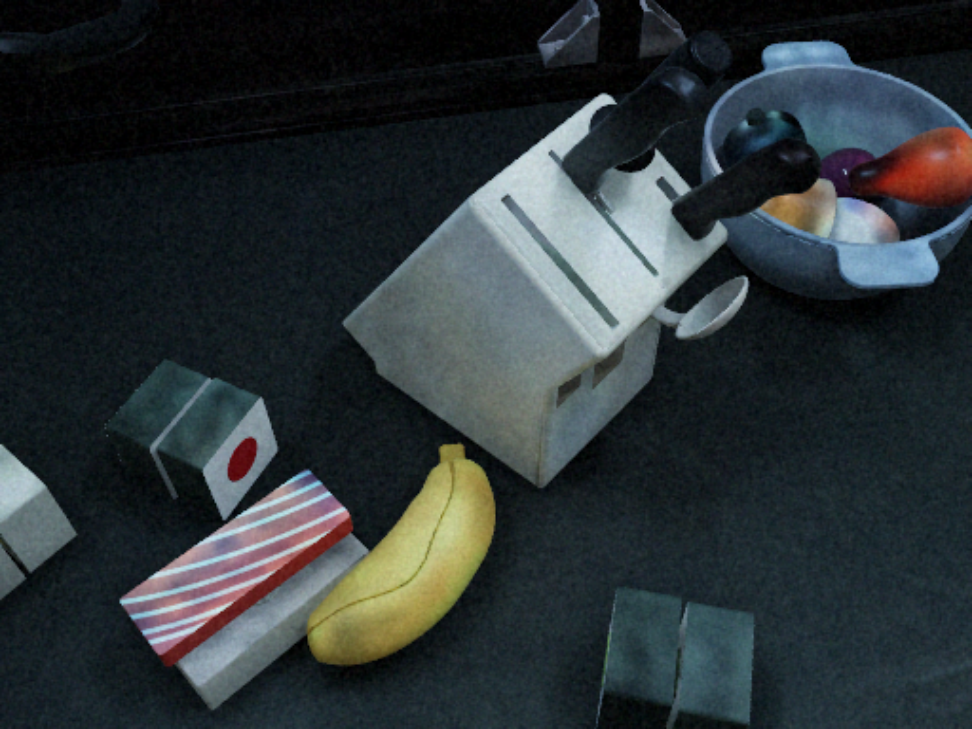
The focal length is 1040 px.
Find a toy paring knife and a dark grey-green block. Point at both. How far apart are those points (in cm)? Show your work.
Toy paring knife: at (790, 154), depth ≈ 29.4 cm
Dark grey-green block: at (644, 625), depth ≈ 33.2 cm
Gap in the image plane ≈ 14.7 cm
Depth gap = 33.2 − 29.4 = 3.8 cm
Distance = √(gap in the image plane² + depth gap²) = √(14.7² + 3.8²) = 15.2 cm
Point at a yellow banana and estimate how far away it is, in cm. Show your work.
Position in the image: (380, 608)
Edge pixels: (340, 664), (485, 476)
Span in pixels = √((485 − 340)² + (664 − 476)²) = 237 px
True span ≈ 8.3 cm
Depth = focal length × true span / span in pixels = 1040 × 8.3 / 237 = 36.4 cm
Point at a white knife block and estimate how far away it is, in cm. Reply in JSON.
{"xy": [545, 300], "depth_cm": 31.8}
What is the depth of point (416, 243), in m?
0.49
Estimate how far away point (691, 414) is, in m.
0.43
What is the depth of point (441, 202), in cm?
51.0
